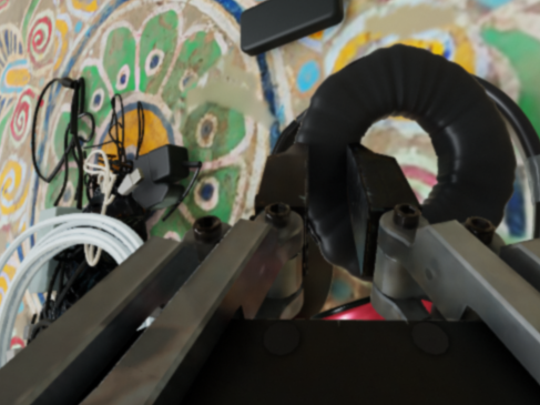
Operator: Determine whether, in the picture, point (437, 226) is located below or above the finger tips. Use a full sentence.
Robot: In the picture, point (437, 226) is below the finger tips.
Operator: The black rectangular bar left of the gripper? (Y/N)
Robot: Y.
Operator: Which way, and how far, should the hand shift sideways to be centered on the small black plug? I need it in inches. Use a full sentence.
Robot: The TCP must translate sideways to align with the small black plug, by 6.0 inches left.
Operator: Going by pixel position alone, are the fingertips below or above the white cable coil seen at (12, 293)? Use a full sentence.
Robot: The fingertips appear above the white cable coil seen at (12, 293) in the camera image.
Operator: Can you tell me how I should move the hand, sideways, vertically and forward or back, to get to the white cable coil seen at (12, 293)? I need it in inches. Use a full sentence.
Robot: Getting the fingertips onto the white cable coil requires moving 11.1 inches left, 7.7 inches down and 4.3 inches forward.
